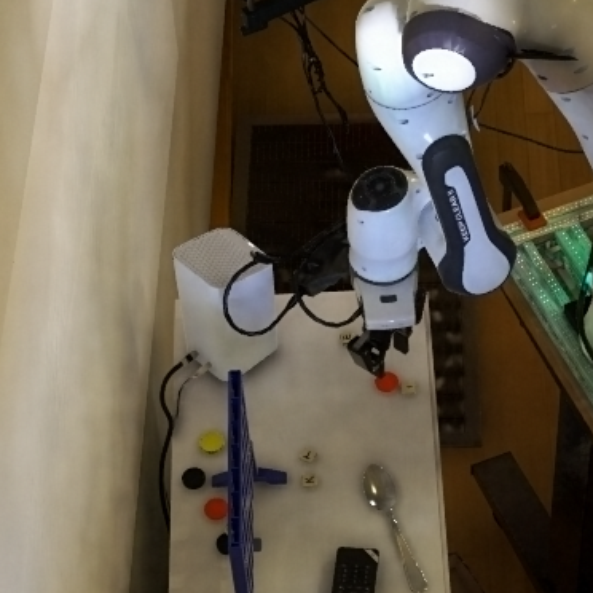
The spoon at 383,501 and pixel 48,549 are 0.71m apart.
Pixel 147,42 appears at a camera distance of 2.87m.
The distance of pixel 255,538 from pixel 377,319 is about 0.32m.
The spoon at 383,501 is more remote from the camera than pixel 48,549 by 0.60m.
